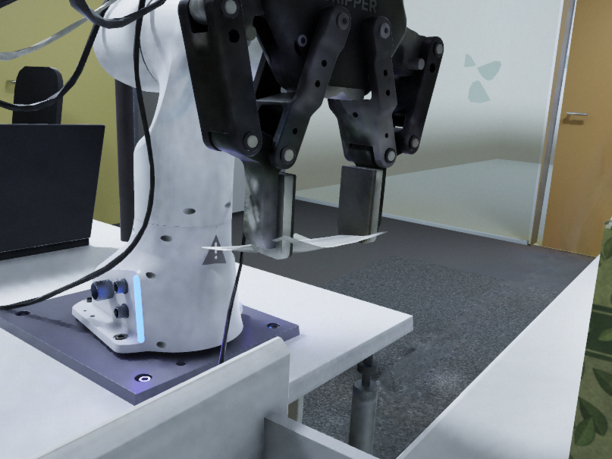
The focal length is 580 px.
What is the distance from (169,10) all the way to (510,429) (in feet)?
1.581

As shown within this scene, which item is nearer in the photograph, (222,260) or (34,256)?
(222,260)

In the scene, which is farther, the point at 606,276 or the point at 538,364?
the point at 538,364

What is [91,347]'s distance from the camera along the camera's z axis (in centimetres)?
66.6

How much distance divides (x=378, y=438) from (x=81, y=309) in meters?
1.330

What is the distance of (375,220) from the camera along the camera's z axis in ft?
0.922

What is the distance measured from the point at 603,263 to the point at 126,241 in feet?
3.487

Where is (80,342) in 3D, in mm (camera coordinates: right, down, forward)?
(-260, 130, 676)

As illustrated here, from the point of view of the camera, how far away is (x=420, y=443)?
0.284 m

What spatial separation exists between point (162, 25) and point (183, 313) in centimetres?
30.2

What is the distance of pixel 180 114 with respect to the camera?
1.926 ft

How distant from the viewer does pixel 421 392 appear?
2.113 m

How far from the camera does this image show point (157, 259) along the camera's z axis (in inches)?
25.14

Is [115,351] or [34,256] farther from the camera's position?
[34,256]

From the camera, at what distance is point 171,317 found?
0.643m

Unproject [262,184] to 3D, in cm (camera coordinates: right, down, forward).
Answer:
(-1.8, -1.8, 23.7)

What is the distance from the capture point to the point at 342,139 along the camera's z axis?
0.936ft
